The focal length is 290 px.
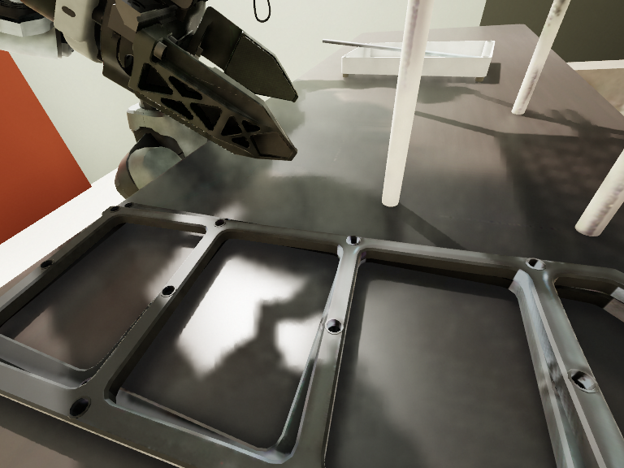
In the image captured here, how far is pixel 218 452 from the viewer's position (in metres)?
0.133

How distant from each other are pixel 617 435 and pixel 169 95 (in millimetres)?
241

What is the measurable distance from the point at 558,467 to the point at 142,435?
0.649 feet

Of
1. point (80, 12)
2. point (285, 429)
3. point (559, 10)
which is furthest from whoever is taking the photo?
point (559, 10)

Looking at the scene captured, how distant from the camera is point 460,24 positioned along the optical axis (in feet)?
5.245

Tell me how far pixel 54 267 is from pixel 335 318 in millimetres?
239

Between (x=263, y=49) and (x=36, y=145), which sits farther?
(x=36, y=145)

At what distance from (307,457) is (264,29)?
2266 millimetres

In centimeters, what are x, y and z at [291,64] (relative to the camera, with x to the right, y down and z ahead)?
(-15.4, -113.9, 195.8)

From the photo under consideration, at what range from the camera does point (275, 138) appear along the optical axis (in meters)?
0.144

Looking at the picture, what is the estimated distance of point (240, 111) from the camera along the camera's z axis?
12.7 cm

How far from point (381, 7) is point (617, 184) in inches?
73.20

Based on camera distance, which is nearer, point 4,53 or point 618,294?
point 618,294

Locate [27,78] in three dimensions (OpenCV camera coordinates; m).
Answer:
(-1.538, -0.838, 1.458)

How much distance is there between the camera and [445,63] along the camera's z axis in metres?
0.611

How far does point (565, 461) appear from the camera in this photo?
0.463 ft

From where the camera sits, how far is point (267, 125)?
135mm

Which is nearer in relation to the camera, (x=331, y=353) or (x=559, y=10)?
(x=331, y=353)

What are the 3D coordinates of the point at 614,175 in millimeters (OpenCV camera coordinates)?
(221, -44, 234)

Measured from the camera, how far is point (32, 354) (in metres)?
0.182

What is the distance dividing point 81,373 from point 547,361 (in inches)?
10.79

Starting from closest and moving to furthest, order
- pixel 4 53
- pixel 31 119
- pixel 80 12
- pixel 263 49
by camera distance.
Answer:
pixel 80 12
pixel 263 49
pixel 4 53
pixel 31 119

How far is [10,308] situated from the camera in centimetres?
20.4
